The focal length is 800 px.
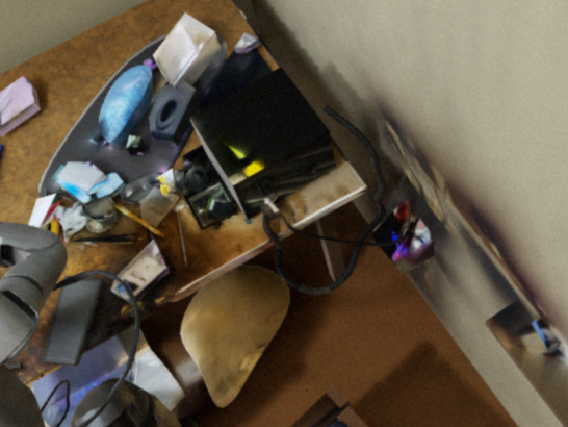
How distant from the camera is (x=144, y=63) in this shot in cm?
165.3

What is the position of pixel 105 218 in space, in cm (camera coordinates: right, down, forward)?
(-33.4, 0.8, 152.1)

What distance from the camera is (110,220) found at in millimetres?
1529

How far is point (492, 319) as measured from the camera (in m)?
1.39

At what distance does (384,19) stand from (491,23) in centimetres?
33.4

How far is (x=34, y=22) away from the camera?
1737mm

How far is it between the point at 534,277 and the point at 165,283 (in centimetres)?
64.1

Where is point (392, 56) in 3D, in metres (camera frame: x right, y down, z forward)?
(0.179, -0.258, 1.301)

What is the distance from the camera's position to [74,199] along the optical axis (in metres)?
1.56

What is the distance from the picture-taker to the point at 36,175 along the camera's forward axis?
5.272 feet

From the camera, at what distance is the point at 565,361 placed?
1.34 m

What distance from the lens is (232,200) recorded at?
1.50 metres

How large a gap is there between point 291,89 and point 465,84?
16.61 inches

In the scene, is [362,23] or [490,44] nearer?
[490,44]

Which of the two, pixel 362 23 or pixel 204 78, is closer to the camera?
pixel 362 23

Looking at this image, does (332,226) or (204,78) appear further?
(332,226)

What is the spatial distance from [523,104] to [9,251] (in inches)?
30.33
